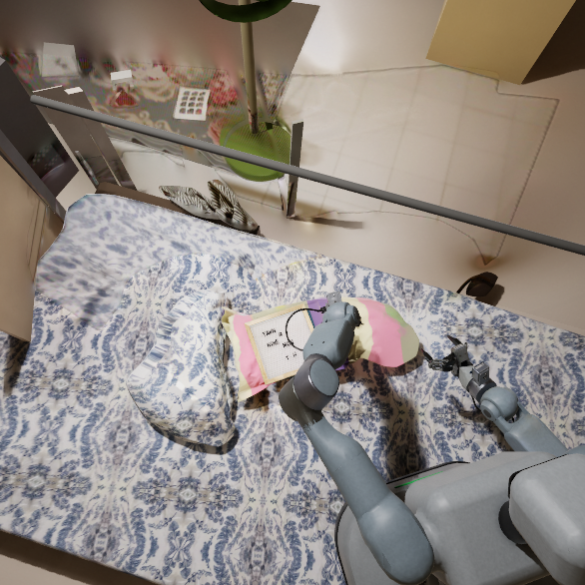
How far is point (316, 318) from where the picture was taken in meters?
1.676

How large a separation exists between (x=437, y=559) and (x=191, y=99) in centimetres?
225.4

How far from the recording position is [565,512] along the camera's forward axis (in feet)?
2.059

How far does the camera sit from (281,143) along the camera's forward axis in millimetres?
2259

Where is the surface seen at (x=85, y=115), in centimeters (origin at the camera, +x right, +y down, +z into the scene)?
(-68.5, -58.5, 150.7)

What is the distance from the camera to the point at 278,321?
1.652 m

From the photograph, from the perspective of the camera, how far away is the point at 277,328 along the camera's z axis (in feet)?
5.395

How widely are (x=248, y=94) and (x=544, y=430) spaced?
1707 millimetres

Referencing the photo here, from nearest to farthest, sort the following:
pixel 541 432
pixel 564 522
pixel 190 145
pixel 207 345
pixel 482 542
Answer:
pixel 564 522
pixel 482 542
pixel 541 432
pixel 190 145
pixel 207 345

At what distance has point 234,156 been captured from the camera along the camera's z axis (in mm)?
1472

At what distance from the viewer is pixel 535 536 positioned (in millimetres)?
658

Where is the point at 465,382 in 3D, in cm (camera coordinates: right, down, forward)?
(51.5, 26.9, 137.6)

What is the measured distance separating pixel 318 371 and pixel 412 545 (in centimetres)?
36.0

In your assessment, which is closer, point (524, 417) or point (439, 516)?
point (439, 516)

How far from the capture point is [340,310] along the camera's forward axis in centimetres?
127.4

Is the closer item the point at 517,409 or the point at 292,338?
the point at 517,409

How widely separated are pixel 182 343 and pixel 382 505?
3.006ft
